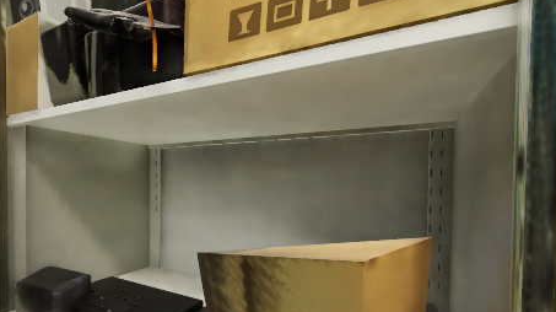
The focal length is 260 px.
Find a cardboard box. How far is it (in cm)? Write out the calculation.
Location: (23, 62)
Opposite edges: (33, 13), (33, 111)
Span in pixels = 111 − 13 = 98 px
True span ≈ 19.0 cm
Distance from the camera = focal length × true span / span in pixels = 260 × 19.0 / 98 = 50.4 cm
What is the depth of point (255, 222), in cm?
74.4
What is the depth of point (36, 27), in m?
0.502
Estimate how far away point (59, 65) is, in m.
0.475
